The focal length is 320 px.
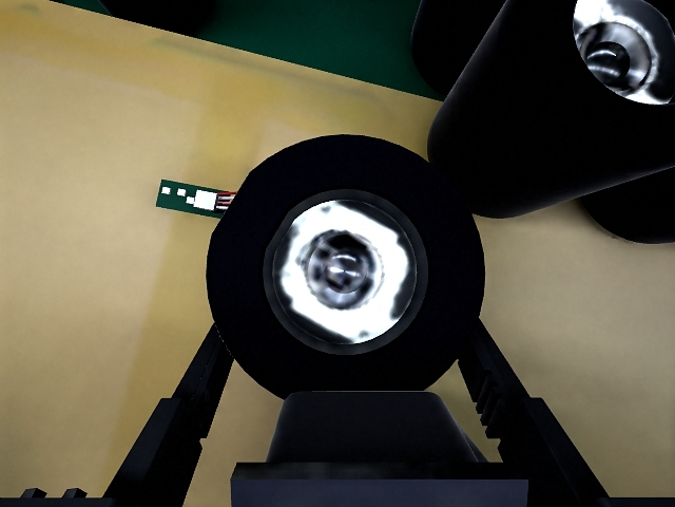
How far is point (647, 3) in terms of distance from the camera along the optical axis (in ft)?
0.388

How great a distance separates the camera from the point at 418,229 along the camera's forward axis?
0.322ft

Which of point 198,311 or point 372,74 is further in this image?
point 372,74

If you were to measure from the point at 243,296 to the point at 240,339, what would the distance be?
0.013 metres

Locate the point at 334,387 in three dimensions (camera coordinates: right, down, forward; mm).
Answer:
(-1, 39, 95)

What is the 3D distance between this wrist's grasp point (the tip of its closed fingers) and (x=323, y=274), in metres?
0.026

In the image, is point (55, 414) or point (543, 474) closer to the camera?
point (543, 474)

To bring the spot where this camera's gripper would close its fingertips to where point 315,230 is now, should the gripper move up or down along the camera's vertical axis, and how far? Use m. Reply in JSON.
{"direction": "up", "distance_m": 0.038}

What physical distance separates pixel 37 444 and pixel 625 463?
359 mm

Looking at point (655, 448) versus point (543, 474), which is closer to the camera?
point (543, 474)

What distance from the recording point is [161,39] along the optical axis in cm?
21.2

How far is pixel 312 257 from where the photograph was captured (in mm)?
113

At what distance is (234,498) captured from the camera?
0.029m

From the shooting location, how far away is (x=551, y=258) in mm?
203

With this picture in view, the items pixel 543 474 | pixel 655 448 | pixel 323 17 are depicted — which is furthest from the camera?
pixel 323 17

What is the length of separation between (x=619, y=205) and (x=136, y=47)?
1.018ft

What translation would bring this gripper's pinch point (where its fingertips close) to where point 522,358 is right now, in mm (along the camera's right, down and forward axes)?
(111, 35, 75)

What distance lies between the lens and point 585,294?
0.202 m

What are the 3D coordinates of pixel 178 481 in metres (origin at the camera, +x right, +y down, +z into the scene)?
(-0.041, 0.059, 0.083)

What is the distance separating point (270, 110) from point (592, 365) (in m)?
0.259

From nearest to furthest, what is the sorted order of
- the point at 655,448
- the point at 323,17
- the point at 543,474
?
1. the point at 543,474
2. the point at 655,448
3. the point at 323,17

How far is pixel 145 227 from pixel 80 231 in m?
0.041

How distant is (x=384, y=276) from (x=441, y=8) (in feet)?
0.549

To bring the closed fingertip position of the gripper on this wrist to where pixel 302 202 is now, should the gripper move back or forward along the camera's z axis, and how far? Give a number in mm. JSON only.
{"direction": "back", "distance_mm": 24}

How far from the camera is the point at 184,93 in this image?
210 millimetres

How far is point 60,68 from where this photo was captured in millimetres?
211

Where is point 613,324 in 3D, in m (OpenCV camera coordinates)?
(0.172, 0.044, 0.200)
